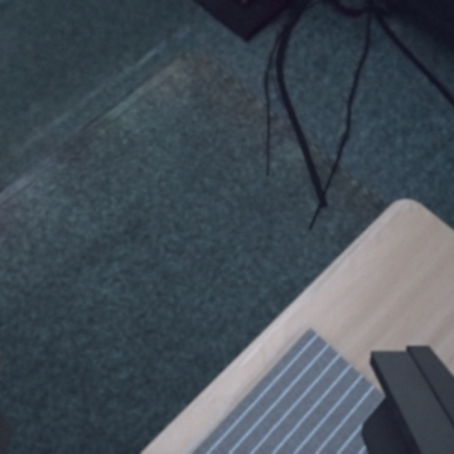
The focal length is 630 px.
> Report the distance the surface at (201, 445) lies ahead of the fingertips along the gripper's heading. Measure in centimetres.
29.8 cm
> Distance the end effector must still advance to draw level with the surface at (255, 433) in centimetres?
30.6 cm
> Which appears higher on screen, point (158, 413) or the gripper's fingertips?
the gripper's fingertips
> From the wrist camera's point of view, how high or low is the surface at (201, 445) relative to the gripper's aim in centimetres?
27.3 cm down
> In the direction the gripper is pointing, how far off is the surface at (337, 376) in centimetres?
34.0 cm
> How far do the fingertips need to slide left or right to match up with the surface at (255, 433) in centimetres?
5.6 cm to the right
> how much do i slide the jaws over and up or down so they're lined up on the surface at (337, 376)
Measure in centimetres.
12.9 cm to the right, then 23.5 cm down
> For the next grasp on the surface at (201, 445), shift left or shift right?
right
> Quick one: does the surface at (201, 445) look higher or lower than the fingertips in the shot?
lower
